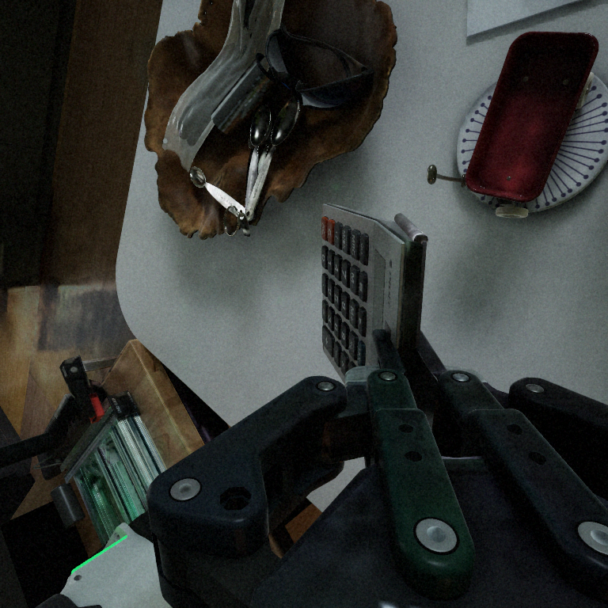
### Report the depth value at the shiny metal cylinder at (233, 108). Roughly is fine.
42cm

### Estimate how far the shiny metal cylinder at (233, 108) sits to the left or right of the gripper tips. Roughly is fine.
12cm to the left

### Which way and how far, horizontally and vertically, to line the fingers up with the measuring spoons at (262, 117)? Roughly is fine.
9cm to the left and 11cm up

### For the gripper to line up with the shiny metal cylinder at (233, 108), what vertical move in the gripper frame is needed? Roughly is fine.
12cm up

### What's the camera depth reading for the measuring spoons at (262, 117)? Roughly is fine.
43cm

